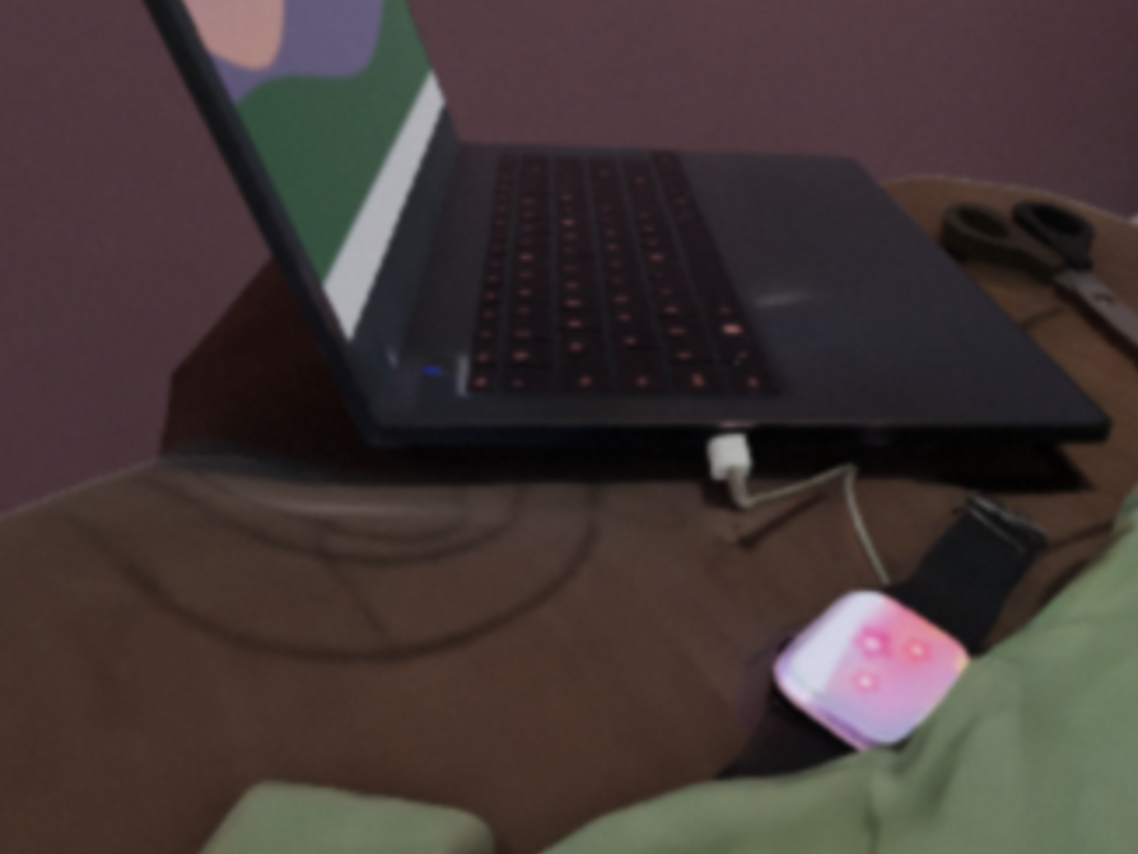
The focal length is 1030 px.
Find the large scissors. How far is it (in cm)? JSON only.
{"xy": [1038, 236], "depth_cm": 50.3}
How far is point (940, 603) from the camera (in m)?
0.265
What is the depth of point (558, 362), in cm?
33.3
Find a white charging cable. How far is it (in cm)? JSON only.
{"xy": [733, 453], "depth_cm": 30.0}
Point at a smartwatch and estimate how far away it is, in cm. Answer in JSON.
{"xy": [933, 628], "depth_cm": 25.0}
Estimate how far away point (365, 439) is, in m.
0.291
